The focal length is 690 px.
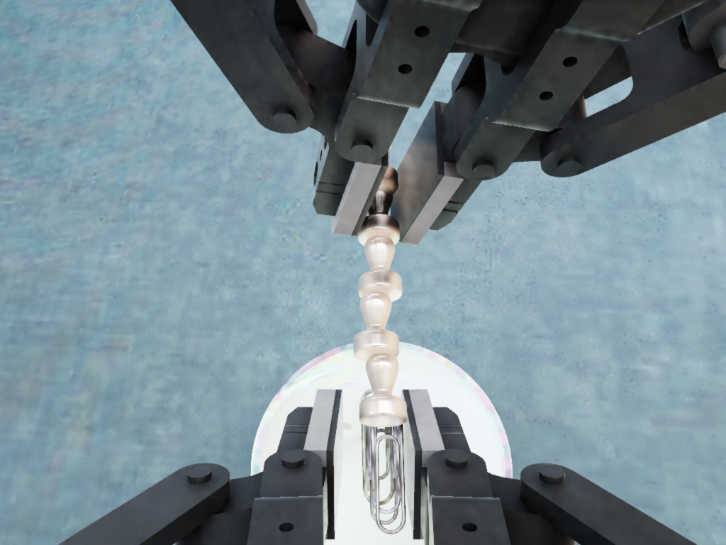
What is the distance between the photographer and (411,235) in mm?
187

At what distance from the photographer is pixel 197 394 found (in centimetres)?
30.4

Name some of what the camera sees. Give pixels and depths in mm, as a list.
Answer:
- paperclip (399, 493): 162 mm
- beaded rod (385, 412): 159 mm

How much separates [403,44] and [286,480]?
3.34 inches

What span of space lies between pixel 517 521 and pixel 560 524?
1.0cm

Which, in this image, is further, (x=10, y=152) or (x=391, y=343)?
(x=10, y=152)

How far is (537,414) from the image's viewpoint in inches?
11.79

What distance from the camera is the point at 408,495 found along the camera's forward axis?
0.168m

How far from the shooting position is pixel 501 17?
11.8cm

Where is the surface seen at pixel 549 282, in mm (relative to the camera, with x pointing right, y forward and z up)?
(89, 328, -5)

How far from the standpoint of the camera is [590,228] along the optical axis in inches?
13.43

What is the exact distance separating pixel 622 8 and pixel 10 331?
30.1cm

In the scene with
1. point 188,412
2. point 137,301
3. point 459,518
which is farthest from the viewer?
point 137,301

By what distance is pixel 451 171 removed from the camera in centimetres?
16.2

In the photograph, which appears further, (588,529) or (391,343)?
(391,343)

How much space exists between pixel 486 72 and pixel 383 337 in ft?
0.215

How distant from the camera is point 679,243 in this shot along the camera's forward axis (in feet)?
1.106

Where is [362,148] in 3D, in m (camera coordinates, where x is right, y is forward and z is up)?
(0.000, 0.148, 0.027)
